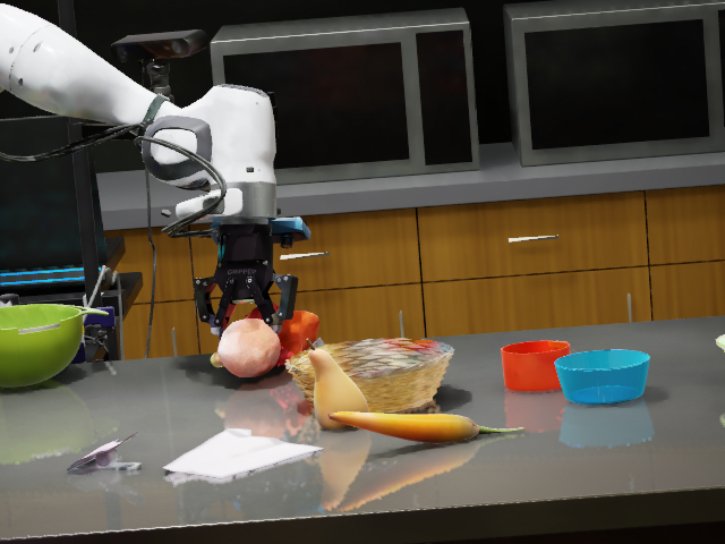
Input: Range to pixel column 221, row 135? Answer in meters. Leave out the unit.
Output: 3.67
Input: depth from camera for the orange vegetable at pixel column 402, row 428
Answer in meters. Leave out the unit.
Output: 3.23
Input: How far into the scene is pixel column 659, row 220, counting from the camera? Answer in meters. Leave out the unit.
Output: 5.50
